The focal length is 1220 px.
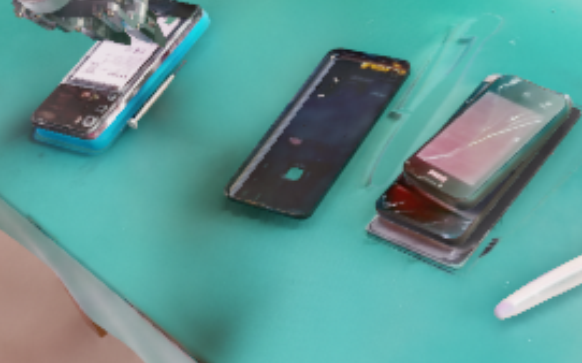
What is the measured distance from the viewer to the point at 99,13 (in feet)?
2.790

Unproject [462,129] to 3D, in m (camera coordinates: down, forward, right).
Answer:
(-0.036, 0.846, 0.120)

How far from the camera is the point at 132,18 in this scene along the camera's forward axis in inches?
34.30

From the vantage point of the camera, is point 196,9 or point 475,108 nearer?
point 475,108

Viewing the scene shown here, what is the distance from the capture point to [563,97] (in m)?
0.842

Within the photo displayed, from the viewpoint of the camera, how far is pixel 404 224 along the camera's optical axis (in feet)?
2.692

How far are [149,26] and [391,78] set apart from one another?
19.1 cm

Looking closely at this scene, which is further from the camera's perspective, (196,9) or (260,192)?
(196,9)

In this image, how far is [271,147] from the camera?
0.924m

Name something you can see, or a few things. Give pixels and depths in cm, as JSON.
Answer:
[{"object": "blue phone cover", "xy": [202, 26], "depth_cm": 104.9}, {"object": "open black phone", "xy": [71, 110], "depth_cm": 98.9}, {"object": "small black cracked phone", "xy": [456, 177], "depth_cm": 81.6}, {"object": "black back cover", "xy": [327, 121], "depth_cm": 92.8}, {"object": "phone screen", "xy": [391, 233], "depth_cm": 82.7}]

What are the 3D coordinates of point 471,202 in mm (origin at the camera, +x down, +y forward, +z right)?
(14, 803, 119)

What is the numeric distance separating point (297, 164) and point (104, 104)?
182 mm

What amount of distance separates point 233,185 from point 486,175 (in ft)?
0.642

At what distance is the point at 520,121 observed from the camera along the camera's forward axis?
83.7 centimetres

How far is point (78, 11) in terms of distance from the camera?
871mm

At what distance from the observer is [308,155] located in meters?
0.907

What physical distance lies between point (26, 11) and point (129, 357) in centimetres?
108.1
